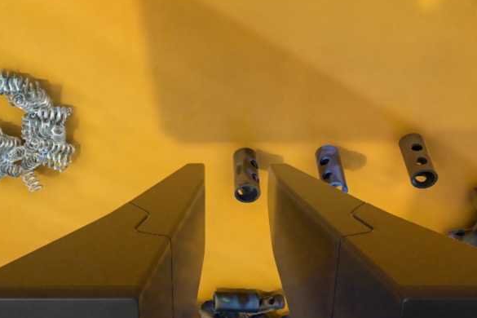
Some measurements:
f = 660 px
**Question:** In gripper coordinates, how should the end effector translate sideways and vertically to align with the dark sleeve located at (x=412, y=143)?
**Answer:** 61 mm right, 27 mm down.

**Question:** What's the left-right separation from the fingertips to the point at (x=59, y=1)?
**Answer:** 49 mm left.

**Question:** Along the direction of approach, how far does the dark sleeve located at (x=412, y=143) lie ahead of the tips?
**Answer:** 63 mm.

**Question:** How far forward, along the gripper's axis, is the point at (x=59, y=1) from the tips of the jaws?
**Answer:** 60 mm.

